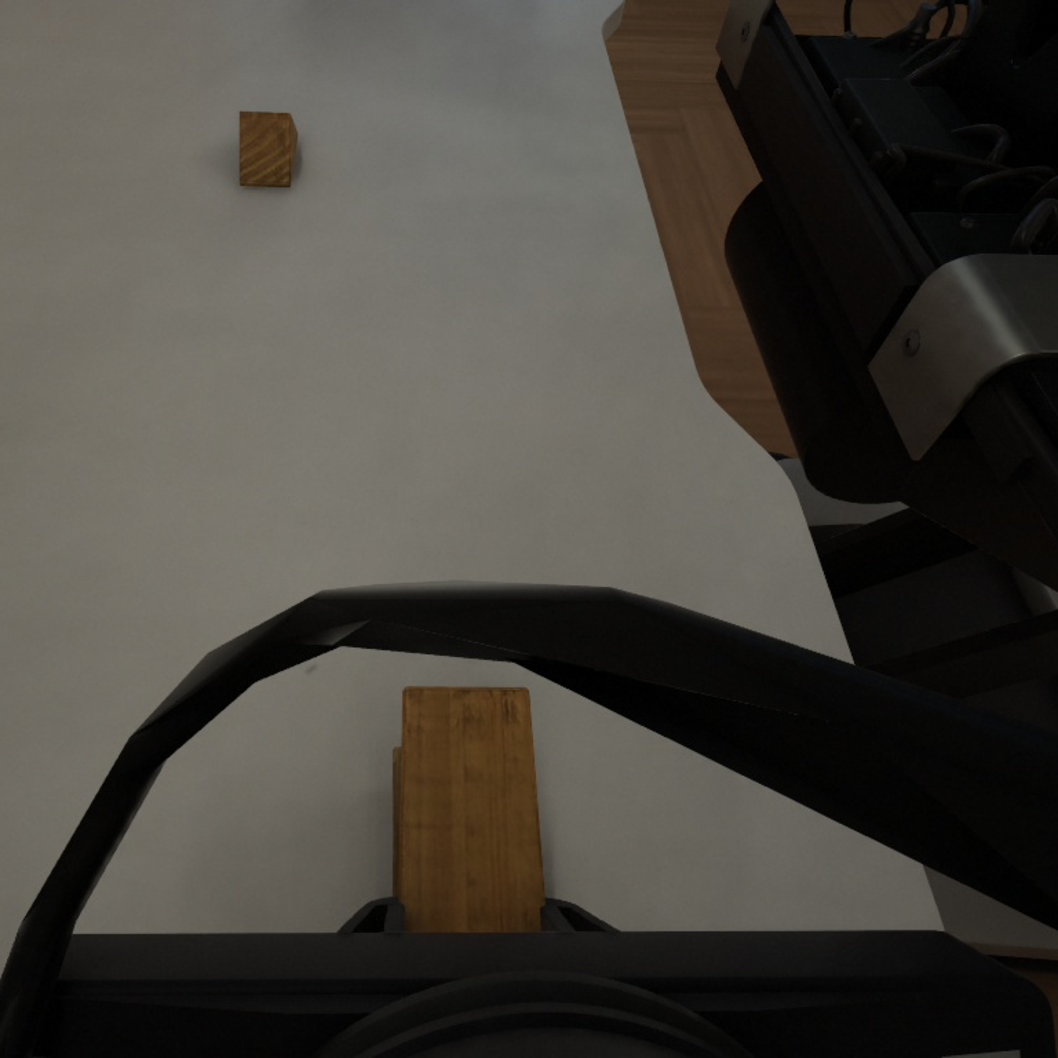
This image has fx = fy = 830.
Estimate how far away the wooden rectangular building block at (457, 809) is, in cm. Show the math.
Real size ≈ 3.0 cm
Opposite edges: (399, 809), (538, 809)
Size in pixels = 538 - 399 = 139 px
Distance = focal length × real size / size in pixels = 830 × 3.0 / 139 = 17.9 cm
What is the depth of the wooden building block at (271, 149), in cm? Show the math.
Real size ≈ 2.8 cm
Opposite edges: (239, 149), (296, 149)
Size in pixels = 296 - 239 = 57 px
Distance = focal length × real size / size in pixels = 830 × 2.8 / 57 = 40.8 cm
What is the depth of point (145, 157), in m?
0.416
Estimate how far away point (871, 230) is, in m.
0.354
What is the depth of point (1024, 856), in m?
0.023
